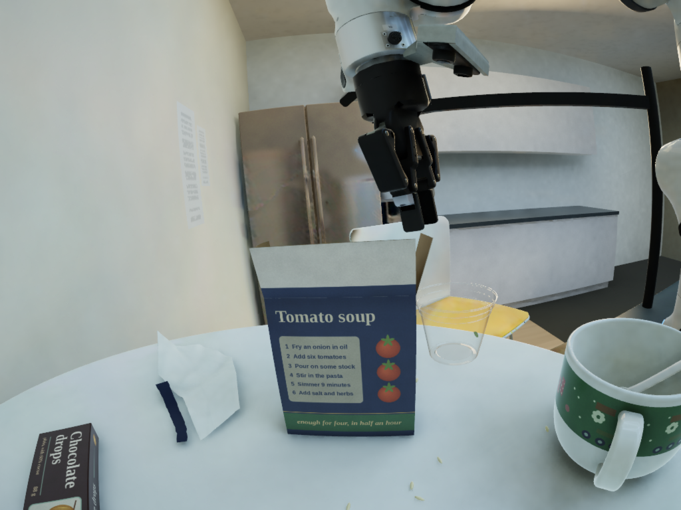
Q: What is the depth value of point [178, 123] (metres)? Answer in a sentence.
A: Seen from the camera, point [178, 123] lies at a depth of 1.134 metres.
Q: Length of the straight line joining the dark thin strip at [173, 404] and the dark blue box at [326, 326] (metres)? Answer in a sentence.
A: Measured in 3D, the distance from the dark thin strip at [173, 404] to the dark blue box at [326, 326] is 0.204 metres.
Q: Give me the depth of the dark blue box at [326, 326]. I need it in metres. Answer in a sentence.
A: Relative to the camera, the dark blue box at [326, 326] sits at a depth of 0.236 metres.
Q: Please verify whether the lens is less than 0.08 metres from the white spoon at [644, 386].
A: No
